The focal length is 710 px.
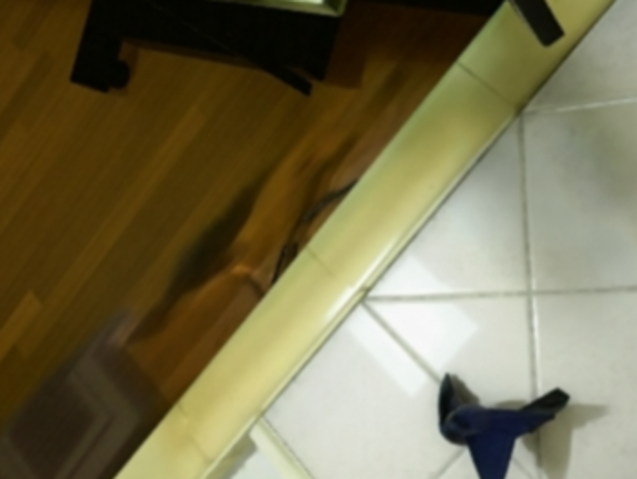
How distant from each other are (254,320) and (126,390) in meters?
1.324

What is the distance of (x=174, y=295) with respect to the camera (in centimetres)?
167.6

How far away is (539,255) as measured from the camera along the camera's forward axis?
16.10 inches

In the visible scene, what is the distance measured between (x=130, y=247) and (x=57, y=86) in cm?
52.0

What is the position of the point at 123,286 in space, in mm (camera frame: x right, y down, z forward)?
(-472, 113, 1751)

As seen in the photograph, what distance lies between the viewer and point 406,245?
44.5 centimetres

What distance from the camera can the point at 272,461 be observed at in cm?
48.2

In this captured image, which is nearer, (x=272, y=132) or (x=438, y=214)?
(x=438, y=214)

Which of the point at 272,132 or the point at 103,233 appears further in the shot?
the point at 103,233

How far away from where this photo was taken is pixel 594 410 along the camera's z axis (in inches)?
15.22

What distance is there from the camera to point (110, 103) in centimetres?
183.3

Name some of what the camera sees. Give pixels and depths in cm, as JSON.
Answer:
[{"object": "dark blue toy", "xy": [482, 434], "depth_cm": 36.9}]

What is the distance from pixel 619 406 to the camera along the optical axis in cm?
38.1

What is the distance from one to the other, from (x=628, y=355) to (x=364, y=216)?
0.179 metres

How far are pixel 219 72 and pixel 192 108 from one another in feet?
0.361

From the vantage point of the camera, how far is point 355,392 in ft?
1.493

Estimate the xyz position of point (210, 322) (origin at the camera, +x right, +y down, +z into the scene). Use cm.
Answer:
(-24.2, 18.8, 162.0)

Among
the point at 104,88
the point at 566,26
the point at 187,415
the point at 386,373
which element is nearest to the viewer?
the point at 566,26
